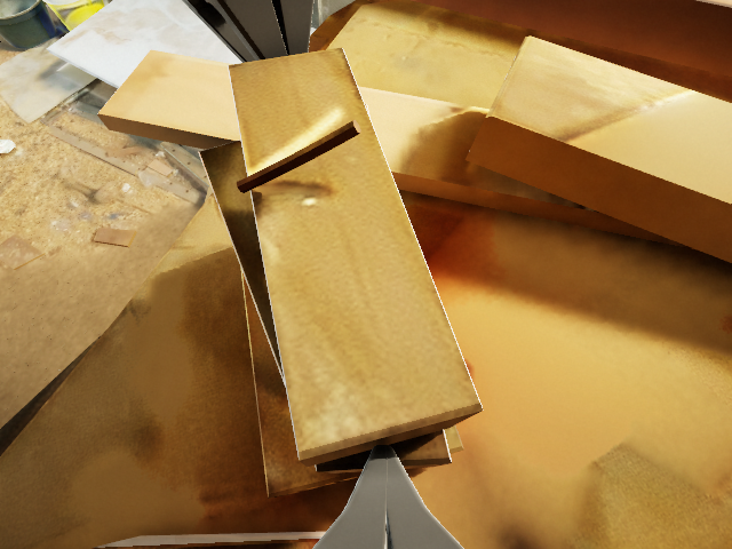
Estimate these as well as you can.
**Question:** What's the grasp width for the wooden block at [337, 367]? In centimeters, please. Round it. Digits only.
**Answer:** 4

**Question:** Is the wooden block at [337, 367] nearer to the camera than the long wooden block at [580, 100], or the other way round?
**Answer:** wooden block

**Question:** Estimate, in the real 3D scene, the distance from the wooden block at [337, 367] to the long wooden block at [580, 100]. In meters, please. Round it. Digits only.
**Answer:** 0.22

